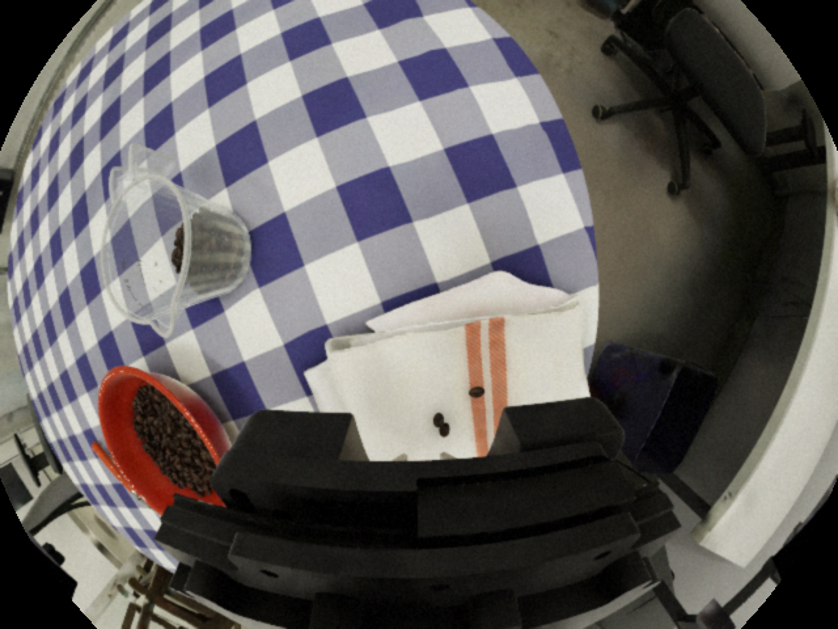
Along the line the hand is pointing, how far ahead of the fingertips does the clear plastic measuring cup @ (155,290) lie?
4.7 centimeters
Are my finger tips less than 10 centimeters off from the spot at pixel (571,156)? True or false?
false
I need to know whether the spot at pixel (470,133) is less than 30 centimeters from the hand's fingertips. True or false?
true
Lateral shift needed to align the end effector with the clear plastic measuring cup @ (155,290)?
18.1 centimeters left
